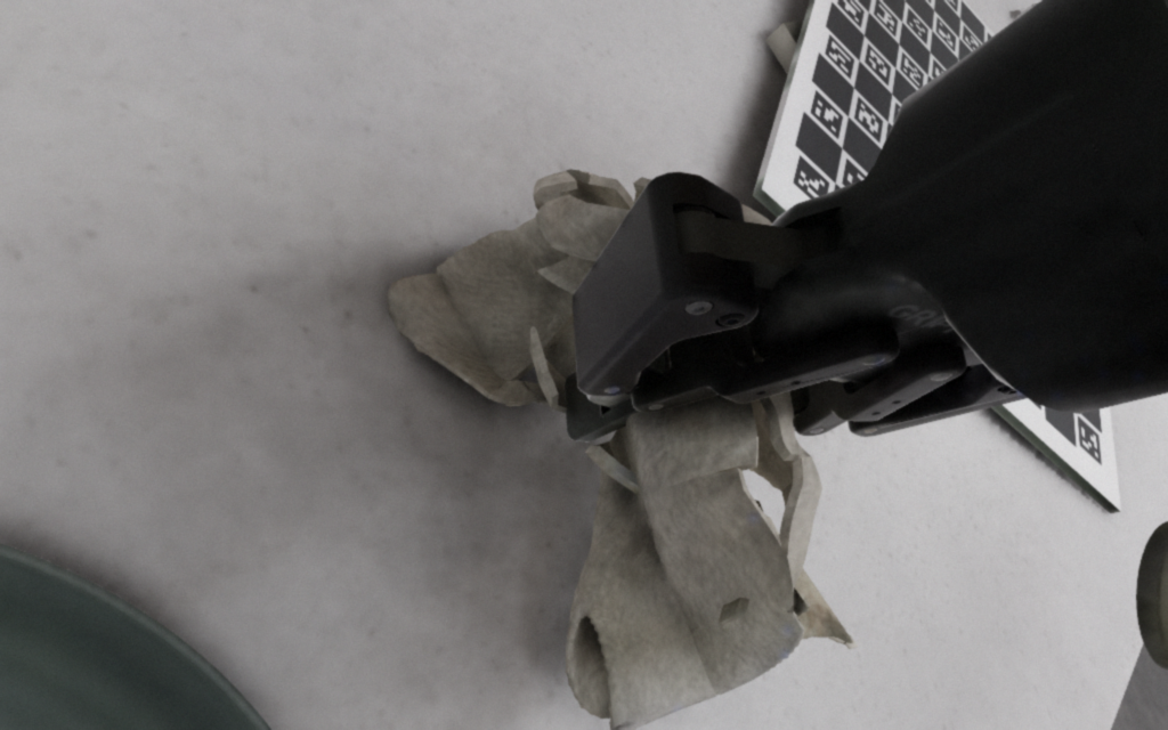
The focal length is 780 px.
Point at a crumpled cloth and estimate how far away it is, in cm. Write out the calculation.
Location: (699, 601)
Edge pixels: (577, 584), (810, 531)
Size in pixels = sqrt((810 - 577)^2 + (584 - 531)^2) = 239 px
Real size ≈ 6.5 cm
Depth = focal length * real size / size in pixels = 780 * 6.5 / 239 = 21.2 cm
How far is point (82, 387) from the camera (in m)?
0.206
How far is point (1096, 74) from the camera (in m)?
0.117
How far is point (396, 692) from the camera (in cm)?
21.6
